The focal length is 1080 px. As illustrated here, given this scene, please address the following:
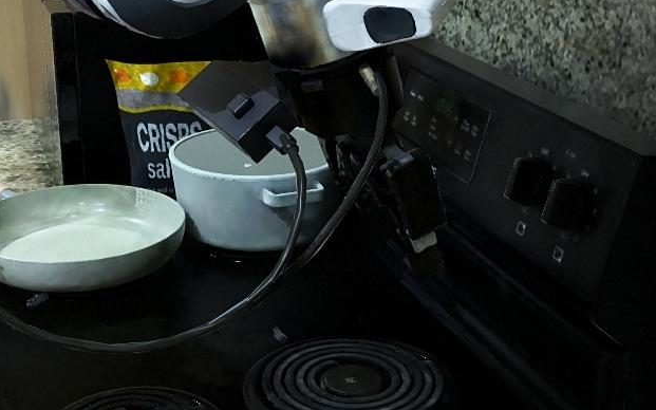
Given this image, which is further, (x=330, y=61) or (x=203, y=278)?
(x=203, y=278)

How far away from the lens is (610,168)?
3.307ft

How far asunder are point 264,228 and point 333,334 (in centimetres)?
22.4

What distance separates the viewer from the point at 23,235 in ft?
4.900

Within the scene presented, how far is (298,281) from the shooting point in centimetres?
140.1

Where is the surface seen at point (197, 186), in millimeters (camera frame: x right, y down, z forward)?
(-174, -25, 1432)

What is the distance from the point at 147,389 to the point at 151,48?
2.378 ft

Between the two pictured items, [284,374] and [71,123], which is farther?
[71,123]

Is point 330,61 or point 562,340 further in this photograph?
point 562,340

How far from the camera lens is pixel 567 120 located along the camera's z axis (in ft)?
3.549

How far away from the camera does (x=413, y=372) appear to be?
3.794ft

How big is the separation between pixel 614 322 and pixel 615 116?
24.3 centimetres

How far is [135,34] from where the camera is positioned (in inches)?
66.30

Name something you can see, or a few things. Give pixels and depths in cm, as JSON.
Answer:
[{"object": "frying pan", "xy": [75, 218], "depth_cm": 154.6}, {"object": "range knob", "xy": [573, 199], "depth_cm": 103.2}]

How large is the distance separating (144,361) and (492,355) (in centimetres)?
38.5

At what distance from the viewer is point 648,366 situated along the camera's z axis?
105.5cm

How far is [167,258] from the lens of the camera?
4.529 feet

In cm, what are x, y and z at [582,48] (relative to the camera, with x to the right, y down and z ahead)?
(27.9, -17.2, 119.6)
